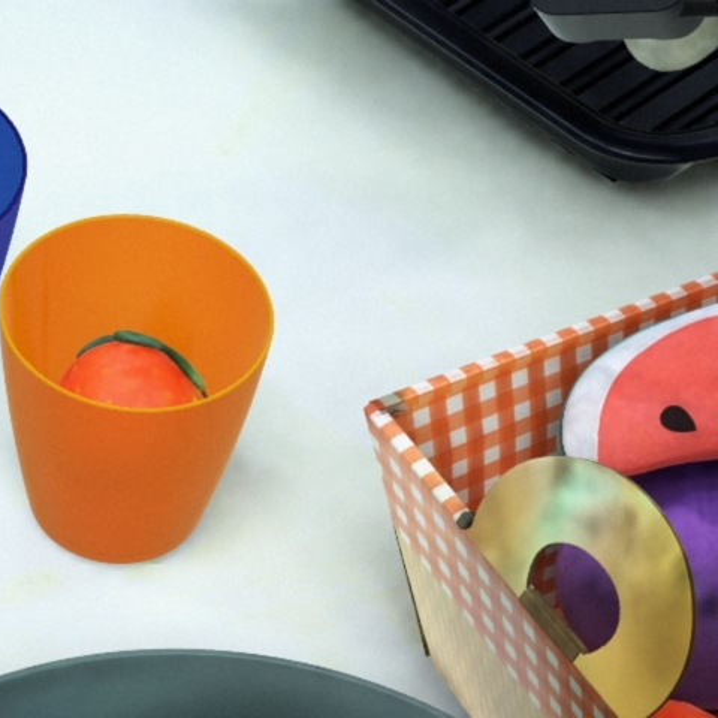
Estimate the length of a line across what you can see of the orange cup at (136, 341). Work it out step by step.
Real span ≈ 10.0 cm
Endpoints: (136, 214), (136, 562)
Apparent span = 562 - 214 = 348 px
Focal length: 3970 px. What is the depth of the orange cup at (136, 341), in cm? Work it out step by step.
Distance from the camera = focal length * real span / apparent span = 3970 * 10.0 / 348 = 114.1 cm
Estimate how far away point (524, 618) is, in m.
1.024
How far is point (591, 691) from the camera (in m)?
1.003
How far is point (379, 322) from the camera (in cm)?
122.8
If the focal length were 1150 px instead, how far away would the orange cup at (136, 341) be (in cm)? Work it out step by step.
Distance from the camera = focal length * real span / apparent span = 1150 * 10.0 / 348 = 33.0 cm
